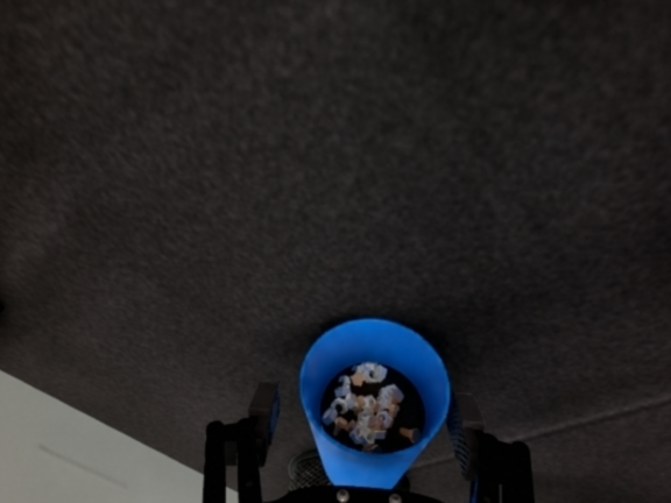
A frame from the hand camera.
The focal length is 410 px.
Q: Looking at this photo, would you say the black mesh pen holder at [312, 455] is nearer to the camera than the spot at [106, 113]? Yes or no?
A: No
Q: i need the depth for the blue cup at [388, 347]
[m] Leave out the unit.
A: 0.196
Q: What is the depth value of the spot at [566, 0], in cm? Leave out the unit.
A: 10.2
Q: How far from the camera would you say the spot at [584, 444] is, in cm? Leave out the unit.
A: 22.4
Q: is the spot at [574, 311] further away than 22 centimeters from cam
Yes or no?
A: No
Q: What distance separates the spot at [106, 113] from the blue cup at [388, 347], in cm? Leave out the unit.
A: 15.1
